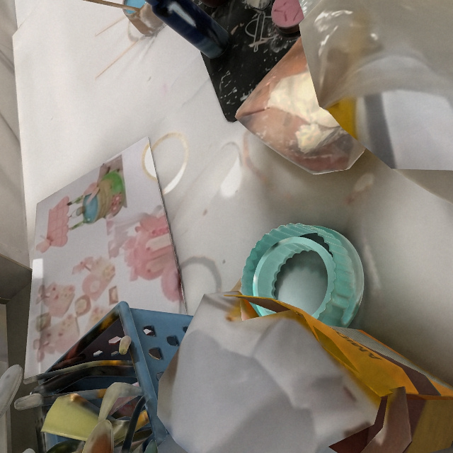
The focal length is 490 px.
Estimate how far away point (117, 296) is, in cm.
46.5
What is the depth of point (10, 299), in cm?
57.1
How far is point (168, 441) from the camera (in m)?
0.314
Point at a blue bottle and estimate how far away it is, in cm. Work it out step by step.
Position in the image: (215, 37)
Endpoints: (181, 36), (202, 9)
Apparent span = sqrt((202 - 181)**2 + (36 - 9)**2) = 34 px
True span ~ 3.1 cm
Distance = focal length * true span / apparent span = 490 * 3.1 / 34 = 44.7 cm
